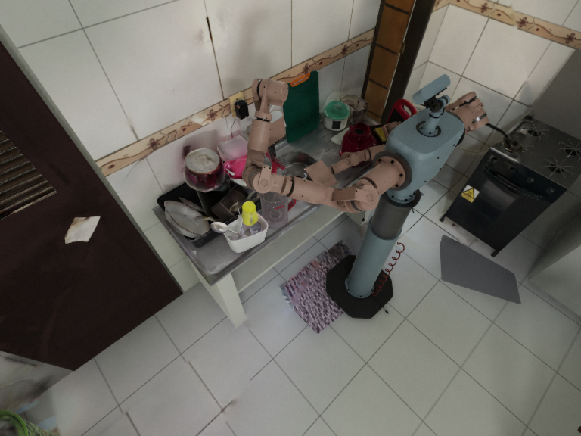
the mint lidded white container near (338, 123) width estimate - 0.15 metres
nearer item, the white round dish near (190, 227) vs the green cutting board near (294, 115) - The white round dish
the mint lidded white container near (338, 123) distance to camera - 1.98 metres
